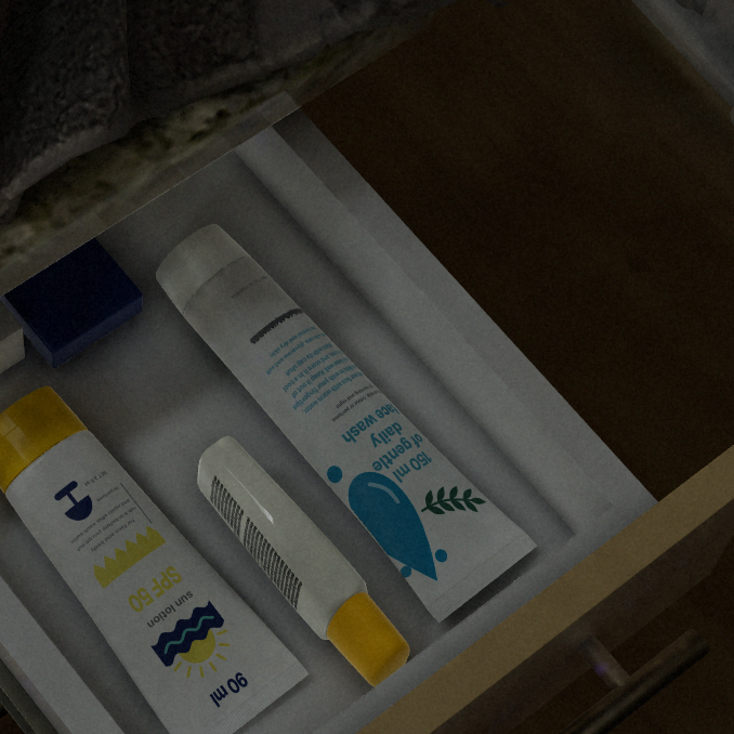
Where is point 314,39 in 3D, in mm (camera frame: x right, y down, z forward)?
(-21, -131, 952)

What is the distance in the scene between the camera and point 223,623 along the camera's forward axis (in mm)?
962

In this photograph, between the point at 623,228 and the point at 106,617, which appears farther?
the point at 623,228

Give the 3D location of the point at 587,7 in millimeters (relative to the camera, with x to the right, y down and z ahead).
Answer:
(185, -303, 1998)

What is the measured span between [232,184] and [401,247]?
10.4 centimetres

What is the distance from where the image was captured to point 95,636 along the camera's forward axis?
969mm

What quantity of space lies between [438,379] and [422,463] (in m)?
0.055

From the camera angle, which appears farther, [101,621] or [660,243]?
[660,243]

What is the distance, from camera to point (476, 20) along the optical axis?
1.982m

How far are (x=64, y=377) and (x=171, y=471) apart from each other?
0.208 ft

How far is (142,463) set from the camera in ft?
3.296

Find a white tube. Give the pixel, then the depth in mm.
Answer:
(188, 645), 955 mm

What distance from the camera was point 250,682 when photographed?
95.9 cm

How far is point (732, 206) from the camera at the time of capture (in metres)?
1.923

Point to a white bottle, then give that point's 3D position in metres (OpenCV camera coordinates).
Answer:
(298,538), at (-0.027, 0.069, 0.951)

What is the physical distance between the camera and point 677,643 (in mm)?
945

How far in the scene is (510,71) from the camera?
1.962m

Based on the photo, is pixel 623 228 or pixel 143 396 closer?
pixel 143 396

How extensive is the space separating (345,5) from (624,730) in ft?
2.892
